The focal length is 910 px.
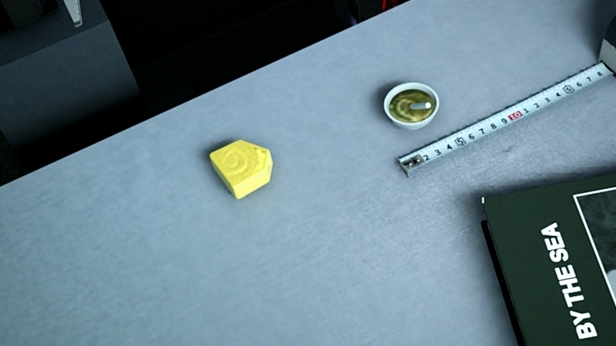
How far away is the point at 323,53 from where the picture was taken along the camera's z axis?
790 mm

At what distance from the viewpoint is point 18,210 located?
0.737 m

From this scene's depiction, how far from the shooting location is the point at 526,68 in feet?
2.461

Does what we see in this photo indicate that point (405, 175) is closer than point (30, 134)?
Yes

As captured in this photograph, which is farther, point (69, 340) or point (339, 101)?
point (339, 101)

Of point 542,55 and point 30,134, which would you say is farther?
point 30,134

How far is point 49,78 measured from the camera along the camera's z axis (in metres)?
0.874

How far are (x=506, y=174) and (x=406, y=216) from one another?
84mm

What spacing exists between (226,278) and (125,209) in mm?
109

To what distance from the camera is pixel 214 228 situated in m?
0.701

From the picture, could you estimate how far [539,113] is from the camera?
722 mm

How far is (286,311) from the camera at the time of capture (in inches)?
25.64

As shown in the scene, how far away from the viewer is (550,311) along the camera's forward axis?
589mm

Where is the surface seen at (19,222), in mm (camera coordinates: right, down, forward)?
(-232, 40, 730)

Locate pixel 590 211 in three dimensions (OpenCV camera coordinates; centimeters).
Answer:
(19.4, 2.7, 62.6)

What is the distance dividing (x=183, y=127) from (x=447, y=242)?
0.246 meters

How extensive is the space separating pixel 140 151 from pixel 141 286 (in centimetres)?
12.9
